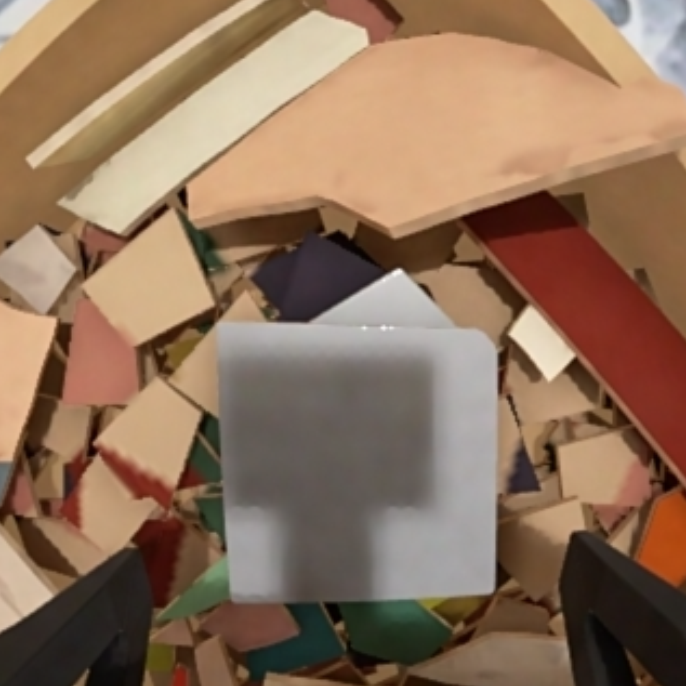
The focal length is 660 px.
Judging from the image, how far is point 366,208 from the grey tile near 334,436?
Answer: 52 mm
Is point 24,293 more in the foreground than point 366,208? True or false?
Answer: false
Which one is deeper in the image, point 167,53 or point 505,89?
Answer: point 167,53
